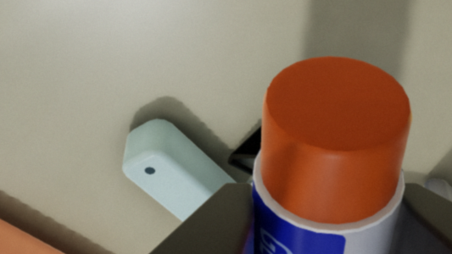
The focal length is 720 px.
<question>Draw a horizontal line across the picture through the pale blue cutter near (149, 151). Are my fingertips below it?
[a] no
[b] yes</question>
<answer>b</answer>
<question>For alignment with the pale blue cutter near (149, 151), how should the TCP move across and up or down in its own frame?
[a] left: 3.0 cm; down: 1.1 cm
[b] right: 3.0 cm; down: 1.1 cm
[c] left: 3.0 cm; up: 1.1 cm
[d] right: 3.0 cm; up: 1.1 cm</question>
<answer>a</answer>
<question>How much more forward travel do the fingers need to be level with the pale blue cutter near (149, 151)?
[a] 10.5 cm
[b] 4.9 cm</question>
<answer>b</answer>
